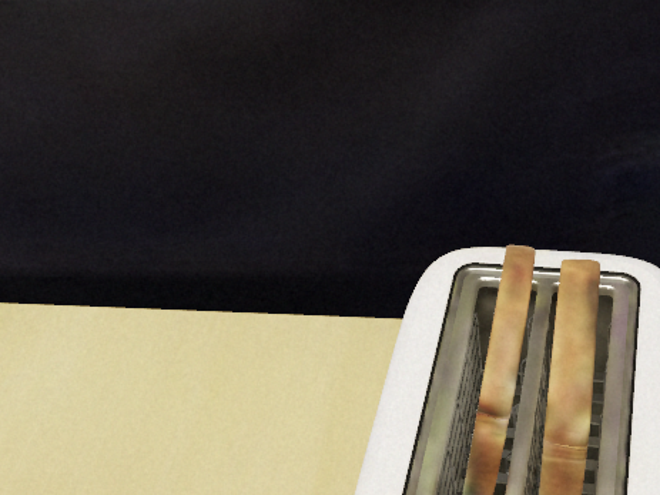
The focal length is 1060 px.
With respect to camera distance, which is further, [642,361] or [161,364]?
[161,364]

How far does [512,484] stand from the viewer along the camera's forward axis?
43.6cm

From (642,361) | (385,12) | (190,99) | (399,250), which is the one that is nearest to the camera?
(642,361)

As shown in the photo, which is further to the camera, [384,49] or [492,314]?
[384,49]

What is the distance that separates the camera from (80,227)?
0.864 m

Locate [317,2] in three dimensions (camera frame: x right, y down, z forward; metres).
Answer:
(-0.009, -0.163, 0.704)

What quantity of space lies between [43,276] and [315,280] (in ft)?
0.785

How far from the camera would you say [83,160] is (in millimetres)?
818

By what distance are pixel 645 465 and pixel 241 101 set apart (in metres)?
0.426

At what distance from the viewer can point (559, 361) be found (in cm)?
43.1

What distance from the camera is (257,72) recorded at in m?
0.739

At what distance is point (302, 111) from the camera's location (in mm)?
758

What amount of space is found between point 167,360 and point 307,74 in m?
0.222

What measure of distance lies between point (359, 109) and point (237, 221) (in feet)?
0.498

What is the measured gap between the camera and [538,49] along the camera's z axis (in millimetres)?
704

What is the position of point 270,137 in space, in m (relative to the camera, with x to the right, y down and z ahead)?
(-0.044, -0.081, 0.777)

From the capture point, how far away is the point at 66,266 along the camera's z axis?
901mm
